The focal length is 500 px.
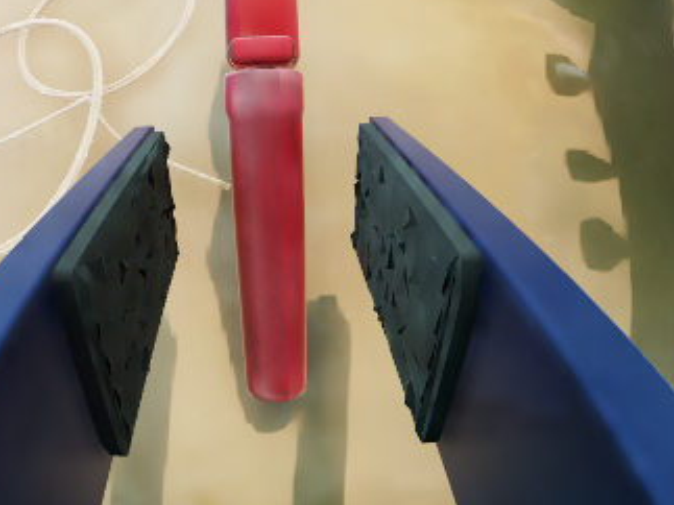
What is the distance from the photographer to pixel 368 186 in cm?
8.1

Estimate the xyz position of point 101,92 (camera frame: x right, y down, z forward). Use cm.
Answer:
(-6.3, -4.5, 12.2)

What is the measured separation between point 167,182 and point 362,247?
36mm

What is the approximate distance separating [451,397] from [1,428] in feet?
0.141

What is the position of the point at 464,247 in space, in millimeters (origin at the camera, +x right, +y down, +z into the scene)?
(12, -1, 46)

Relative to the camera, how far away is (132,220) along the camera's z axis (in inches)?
2.34

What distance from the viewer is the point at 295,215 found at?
0.093 metres

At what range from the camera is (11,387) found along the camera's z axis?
0.030 metres

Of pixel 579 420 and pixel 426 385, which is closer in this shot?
pixel 579 420

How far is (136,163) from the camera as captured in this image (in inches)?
2.59

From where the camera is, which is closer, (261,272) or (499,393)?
(499,393)

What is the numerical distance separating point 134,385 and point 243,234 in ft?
0.137

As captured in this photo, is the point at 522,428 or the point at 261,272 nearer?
the point at 522,428

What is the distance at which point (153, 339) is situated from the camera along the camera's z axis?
0.223ft

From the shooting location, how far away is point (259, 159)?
88 millimetres

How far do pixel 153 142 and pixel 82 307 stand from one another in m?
0.041

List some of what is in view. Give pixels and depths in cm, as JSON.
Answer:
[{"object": "coiled guitar strings", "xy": [94, 99], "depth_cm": 12.1}, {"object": "red string winder", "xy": [280, 366], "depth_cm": 9.8}]

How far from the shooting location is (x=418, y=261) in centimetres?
5.6
